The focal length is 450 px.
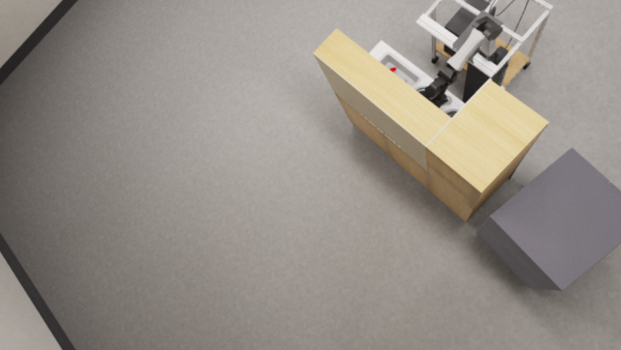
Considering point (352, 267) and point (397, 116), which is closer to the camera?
point (397, 116)

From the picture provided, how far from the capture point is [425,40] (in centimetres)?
310.8

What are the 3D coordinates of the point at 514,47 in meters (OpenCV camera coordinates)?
(1.026, -0.637, 2.267)

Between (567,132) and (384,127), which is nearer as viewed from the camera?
(384,127)

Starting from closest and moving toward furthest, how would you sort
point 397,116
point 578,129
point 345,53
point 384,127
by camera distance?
1. point 397,116
2. point 345,53
3. point 384,127
4. point 578,129

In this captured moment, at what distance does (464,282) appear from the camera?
271.1 centimetres

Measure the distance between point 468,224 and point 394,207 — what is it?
45.9 cm

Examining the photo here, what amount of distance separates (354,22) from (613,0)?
165.0 centimetres

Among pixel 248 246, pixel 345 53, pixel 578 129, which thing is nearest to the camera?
pixel 345 53

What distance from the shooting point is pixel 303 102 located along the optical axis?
3.249 m

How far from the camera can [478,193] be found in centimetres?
182.5

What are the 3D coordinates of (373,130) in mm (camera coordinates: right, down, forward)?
(358, -255, 2586)

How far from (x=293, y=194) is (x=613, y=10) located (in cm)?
234.6

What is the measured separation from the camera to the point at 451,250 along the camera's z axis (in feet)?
9.085

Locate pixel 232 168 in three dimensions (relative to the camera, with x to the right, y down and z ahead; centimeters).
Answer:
(-56.6, -4.8, 328.5)

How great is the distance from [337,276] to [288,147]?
0.955m

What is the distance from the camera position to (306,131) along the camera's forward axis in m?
3.195

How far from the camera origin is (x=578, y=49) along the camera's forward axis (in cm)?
282.8

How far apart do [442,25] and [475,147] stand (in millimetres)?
1584

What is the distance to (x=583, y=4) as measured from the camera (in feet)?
9.444

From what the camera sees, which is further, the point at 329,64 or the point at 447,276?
the point at 447,276

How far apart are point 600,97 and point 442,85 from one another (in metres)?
1.340

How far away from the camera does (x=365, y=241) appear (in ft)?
9.576
